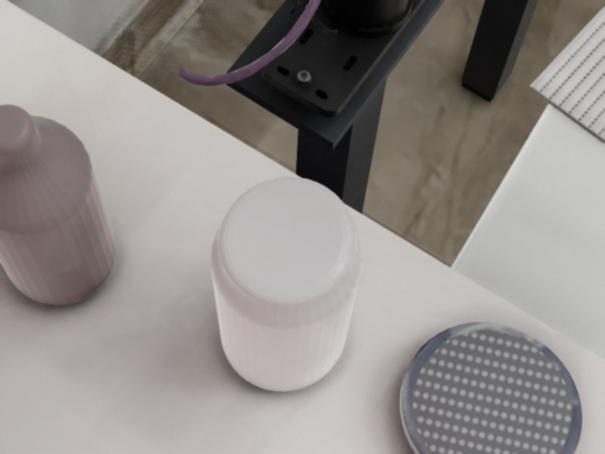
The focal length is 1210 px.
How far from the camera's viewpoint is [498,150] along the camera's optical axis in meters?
1.789

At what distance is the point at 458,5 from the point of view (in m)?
1.888

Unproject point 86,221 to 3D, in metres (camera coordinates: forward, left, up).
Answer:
(0.642, 0.115, 0.003)

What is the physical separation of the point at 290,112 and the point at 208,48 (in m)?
0.942

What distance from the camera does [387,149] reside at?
1.785 metres

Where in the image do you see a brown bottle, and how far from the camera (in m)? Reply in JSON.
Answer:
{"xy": [49, 210], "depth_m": 0.610}

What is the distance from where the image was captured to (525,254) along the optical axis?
2.983 feet

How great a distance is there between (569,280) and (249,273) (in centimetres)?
39.9

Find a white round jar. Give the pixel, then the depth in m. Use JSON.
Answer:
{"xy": [262, 339], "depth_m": 0.610}

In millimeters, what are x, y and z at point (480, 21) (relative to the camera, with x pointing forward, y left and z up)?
(1663, -245, 283)

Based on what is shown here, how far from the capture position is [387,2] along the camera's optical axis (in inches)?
35.02

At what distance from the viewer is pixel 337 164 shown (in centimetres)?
114.7

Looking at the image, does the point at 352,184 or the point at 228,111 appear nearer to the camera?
the point at 352,184

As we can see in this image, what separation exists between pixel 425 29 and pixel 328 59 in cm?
98.5

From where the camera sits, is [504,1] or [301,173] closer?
[301,173]

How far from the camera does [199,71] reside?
6.006 ft

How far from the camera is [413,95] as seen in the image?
1.822 metres

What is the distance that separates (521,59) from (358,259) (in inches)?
52.14
